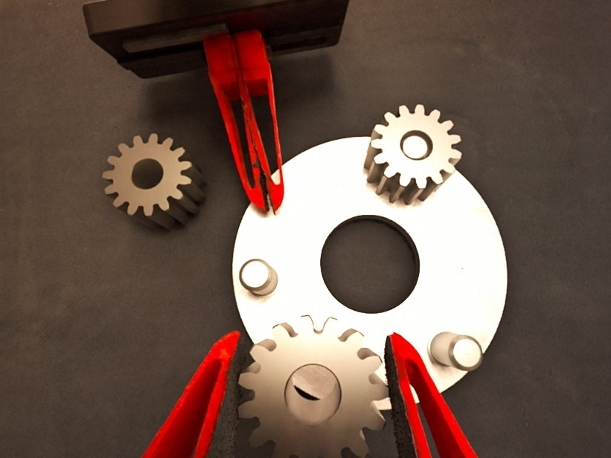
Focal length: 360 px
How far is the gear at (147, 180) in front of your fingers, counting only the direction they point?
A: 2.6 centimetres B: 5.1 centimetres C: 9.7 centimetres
C
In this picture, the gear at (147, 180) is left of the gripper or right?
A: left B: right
A
